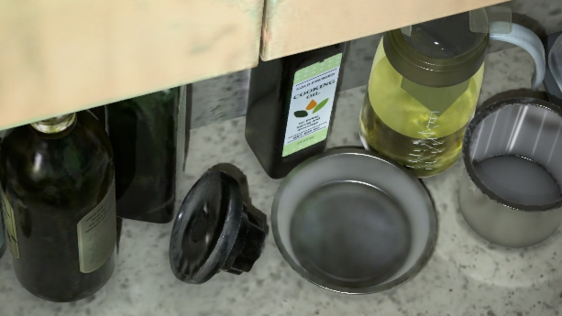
Query: Depth reading at the cup at pixel (528,160)? A rough figure will do.
Result: 1.6 m
Query: Of the point at (196,232) and the point at (294,51), which has the smaller depth?
Result: the point at (294,51)
Query: camera to the point at (521,52) distance pls
A rough figure will do.
Result: 1.7 m
Query: Tell me how far into the scene the black round lid at pixel (200,246) sits, measured from the camera. A rough figure will do.
Result: 1.5 m
Query: Q: distance between the dark green bottle at pixel (62,187) and the cup at pixel (528,160)? A rough figure will do.
Result: 0.4 m
Query: In this picture, how far from the camera is the dark green bottle at pixel (62,187)? A rough figure will do.
Result: 1.4 m
Query: what is distance of the point at (71,221) to the camera
A rough figure will do.
Result: 1.4 m
Query: Need depth of the small gray dish at pixel (348,206) from the camera. A rough figure will do.
Result: 1.6 m
